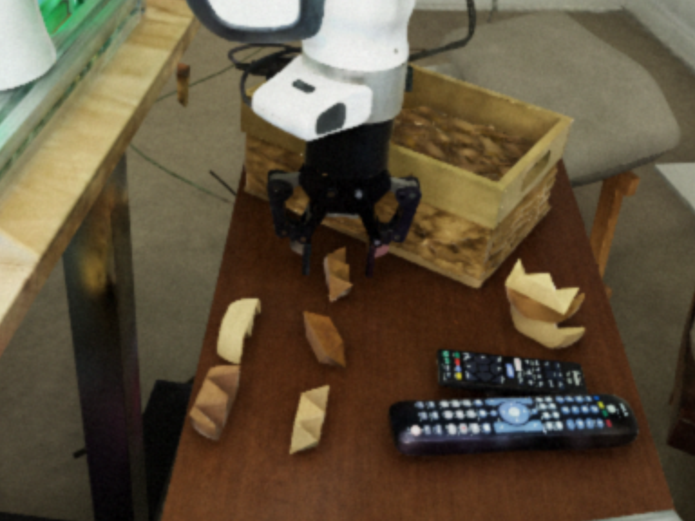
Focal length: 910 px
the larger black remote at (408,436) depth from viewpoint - 0.701 meters
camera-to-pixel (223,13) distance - 0.697 meters
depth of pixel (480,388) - 0.765 meters
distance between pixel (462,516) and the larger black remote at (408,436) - 0.073 meters
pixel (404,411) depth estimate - 0.719 meters
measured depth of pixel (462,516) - 0.673 meters
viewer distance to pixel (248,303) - 0.824 meters
